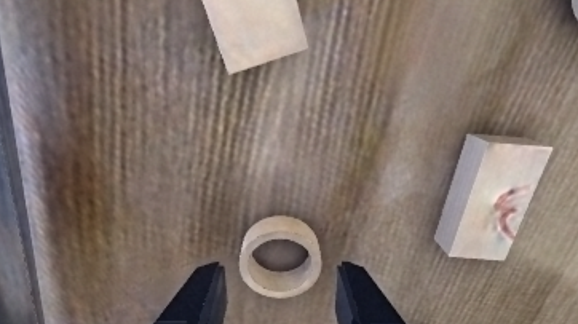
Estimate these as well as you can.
| lens-to-point at (109, 168) distance | 0.145 m. |
| hand-frame displacement to the ring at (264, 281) | Left: 0.009 m, down: 0.015 m and forward: 0.014 m. |
| up/down move to align with the flat wooden block (tool frame) | Up: 0.026 m. |
| in-hand camera vertical offset from the gripper's centerline to the point at (85, 150) | Up: 0.055 m. |
| lateral move to align with the flat wooden block | Right: 0.099 m. |
| left/right shift for the point at (109, 168) | Left: 0.085 m. |
| forward reach from the fingertips to the flat wooden block | 0.010 m. |
